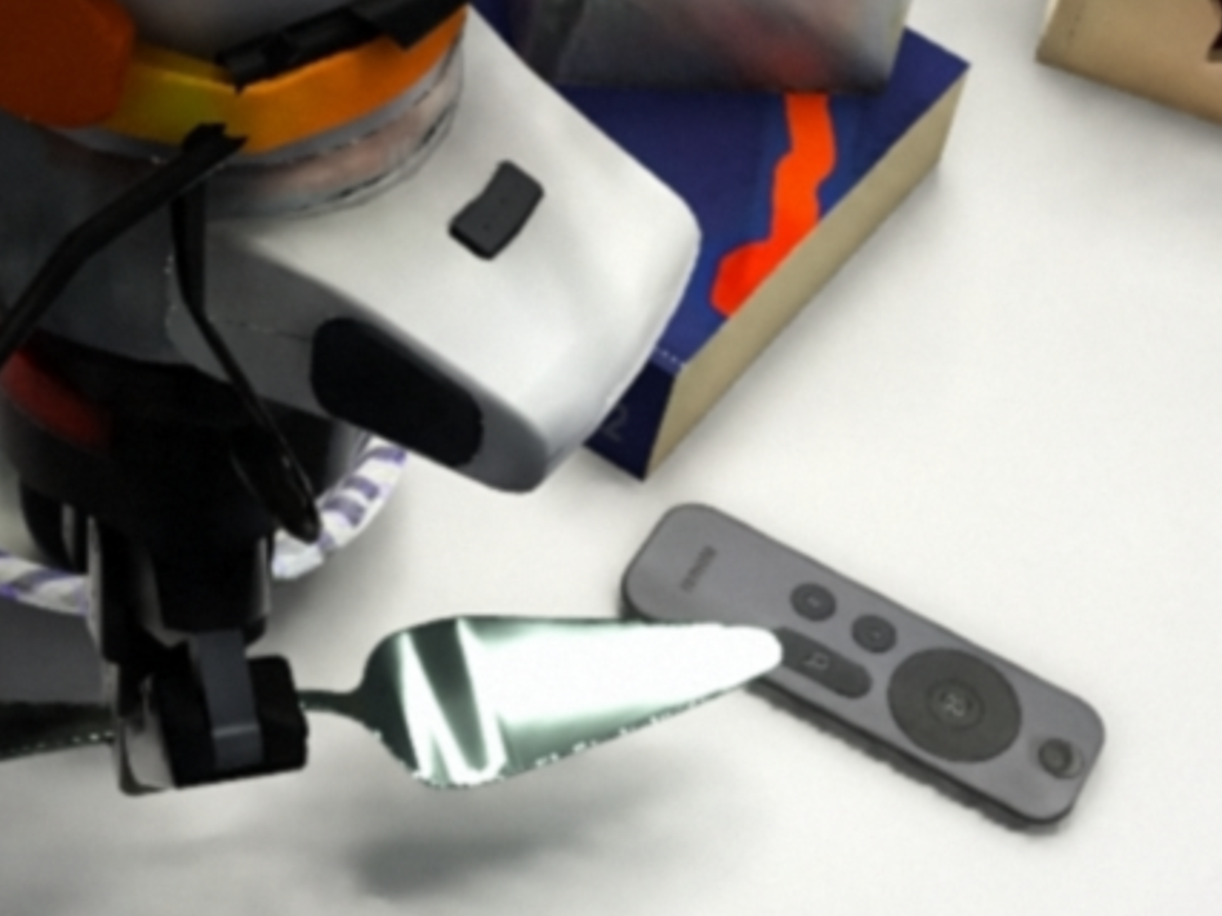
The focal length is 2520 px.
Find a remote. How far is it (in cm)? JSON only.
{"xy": [882, 656], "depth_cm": 71.0}
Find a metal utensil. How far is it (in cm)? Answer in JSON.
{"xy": [545, 711], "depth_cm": 61.9}
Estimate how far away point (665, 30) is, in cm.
74.5
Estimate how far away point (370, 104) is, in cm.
38.5
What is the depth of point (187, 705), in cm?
48.7
